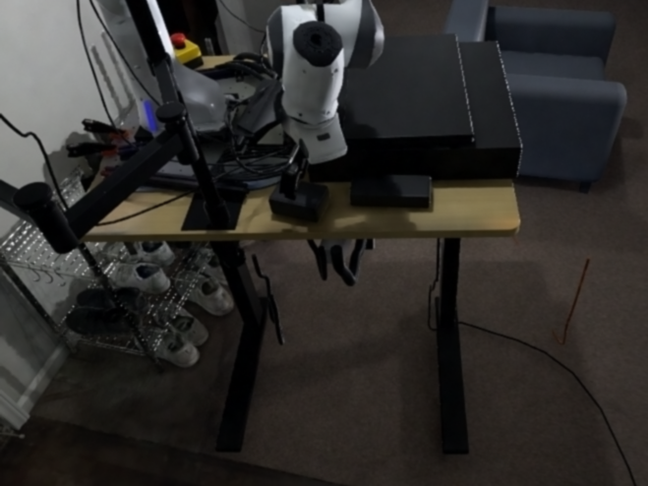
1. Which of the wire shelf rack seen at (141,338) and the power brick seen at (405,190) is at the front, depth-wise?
the power brick
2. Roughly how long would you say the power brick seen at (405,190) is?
6 in
